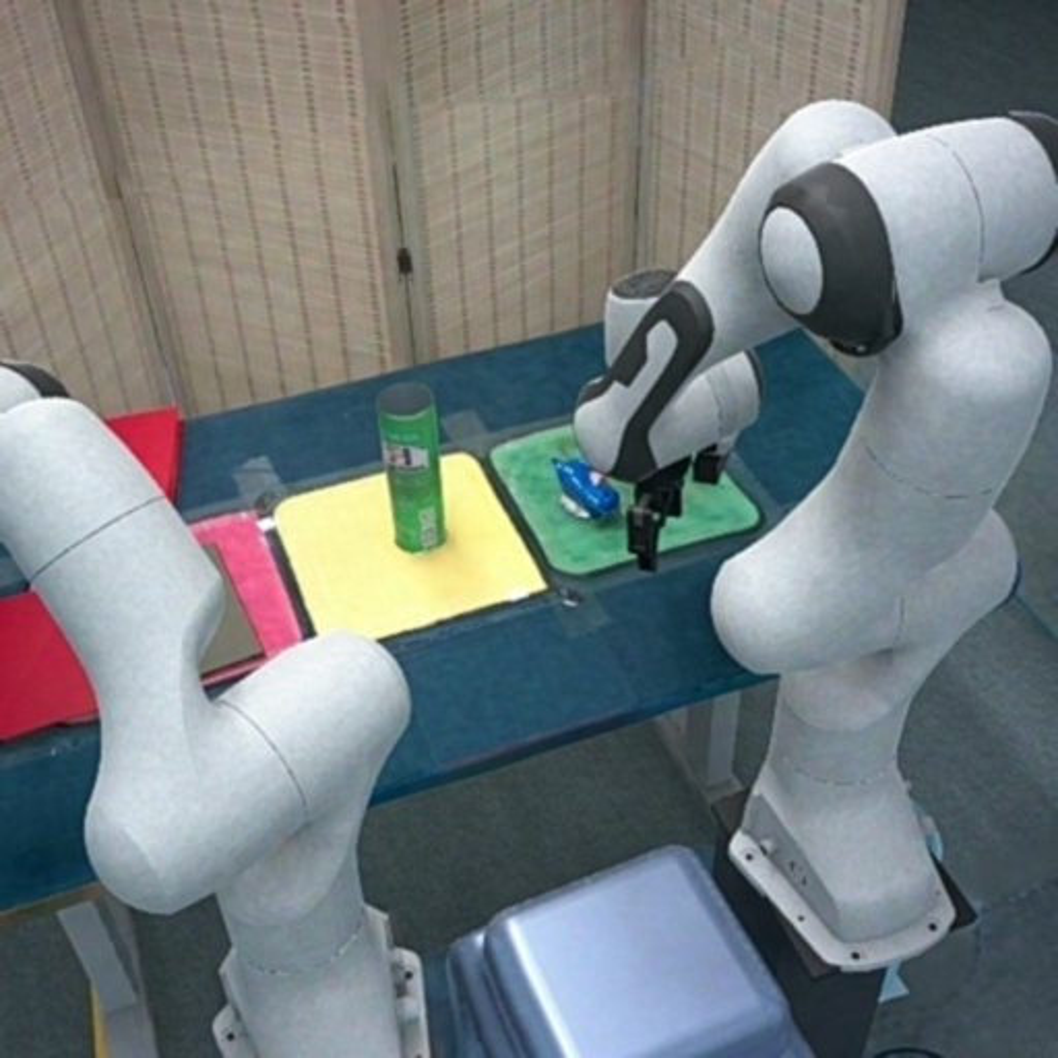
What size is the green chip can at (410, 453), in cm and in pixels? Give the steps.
Physical size ≈ 21.7 cm
Edge pixels: (402, 382), (423, 553)
Size in pixels = √((423 - 402)² + (553 - 382)²) = 172 px
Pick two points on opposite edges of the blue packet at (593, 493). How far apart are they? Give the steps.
Physical size ≈ 11.5 cm
Edge pixels: (553, 458), (618, 516)
Size in pixels = √((618 - 553)² + (516 - 458)²) = 87 px
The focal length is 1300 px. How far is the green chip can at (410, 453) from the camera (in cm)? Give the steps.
Depth = focal length · physical size / size in pixels = 1300 · 21.7 / 172 = 164.0 cm
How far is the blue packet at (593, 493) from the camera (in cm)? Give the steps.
Depth = focal length · physical size / size in pixels = 1300 · 11.5 / 87 = 171.8 cm
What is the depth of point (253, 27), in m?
1.75
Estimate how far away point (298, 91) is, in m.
1.79
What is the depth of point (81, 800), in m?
1.33
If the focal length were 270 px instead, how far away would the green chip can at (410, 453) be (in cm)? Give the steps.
Depth = focal length · physical size / size in pixels = 270 · 21.7 / 172 = 34.1 cm
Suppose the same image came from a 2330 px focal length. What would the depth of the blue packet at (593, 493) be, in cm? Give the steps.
Depth = focal length · physical size / size in pixels = 2330 · 11.5 / 87 = 308.0 cm
